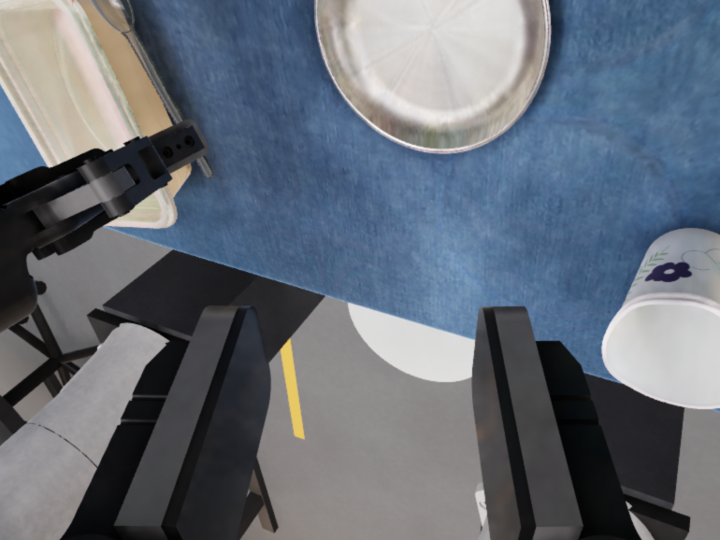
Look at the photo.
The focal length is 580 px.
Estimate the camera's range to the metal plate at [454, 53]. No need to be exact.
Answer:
0.33m
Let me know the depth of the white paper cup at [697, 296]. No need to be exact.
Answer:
0.26m
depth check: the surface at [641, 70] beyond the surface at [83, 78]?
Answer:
no
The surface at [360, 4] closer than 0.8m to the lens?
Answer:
yes
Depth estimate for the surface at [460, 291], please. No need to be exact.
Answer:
0.43m
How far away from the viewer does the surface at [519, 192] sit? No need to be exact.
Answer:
0.36m
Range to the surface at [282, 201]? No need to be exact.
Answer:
0.47m
